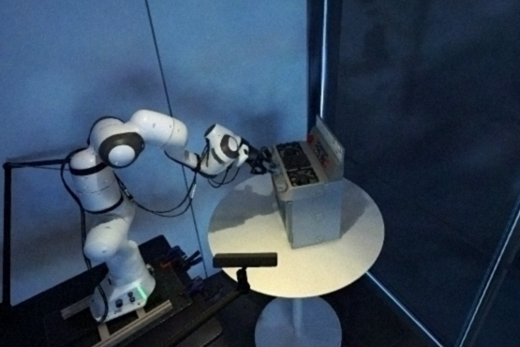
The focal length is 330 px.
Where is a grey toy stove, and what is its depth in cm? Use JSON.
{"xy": [310, 188], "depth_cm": 140.1}
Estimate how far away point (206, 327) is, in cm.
121.3
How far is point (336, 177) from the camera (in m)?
1.424
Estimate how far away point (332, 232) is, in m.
1.573
